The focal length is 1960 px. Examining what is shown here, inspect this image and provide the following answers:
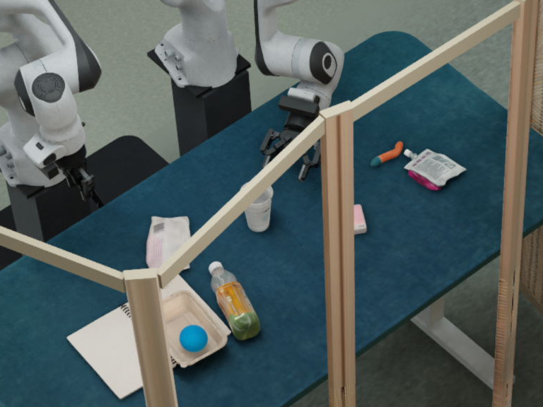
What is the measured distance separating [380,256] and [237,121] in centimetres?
54.9

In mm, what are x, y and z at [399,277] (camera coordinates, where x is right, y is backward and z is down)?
(287, -4385, 165)

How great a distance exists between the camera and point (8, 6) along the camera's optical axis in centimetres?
411.5

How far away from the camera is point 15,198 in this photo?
472.4 cm

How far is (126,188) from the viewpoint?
5.365m

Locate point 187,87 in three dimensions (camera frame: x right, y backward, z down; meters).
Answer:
(-0.207, -4.805, -0.283)

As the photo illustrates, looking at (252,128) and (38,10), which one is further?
(252,128)

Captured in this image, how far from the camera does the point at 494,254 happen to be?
443.1cm

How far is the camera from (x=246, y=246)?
4.467m

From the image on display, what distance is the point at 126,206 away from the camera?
4.565 metres

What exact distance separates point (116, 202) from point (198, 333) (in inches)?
19.50

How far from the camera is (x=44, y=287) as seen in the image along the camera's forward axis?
4.414 metres

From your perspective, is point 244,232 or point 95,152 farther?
point 95,152

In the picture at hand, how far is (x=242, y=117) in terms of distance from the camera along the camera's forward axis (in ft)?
16.213

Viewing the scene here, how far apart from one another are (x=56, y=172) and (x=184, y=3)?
65.2 centimetres

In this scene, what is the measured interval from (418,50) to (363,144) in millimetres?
346

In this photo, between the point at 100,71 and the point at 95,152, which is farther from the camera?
the point at 95,152
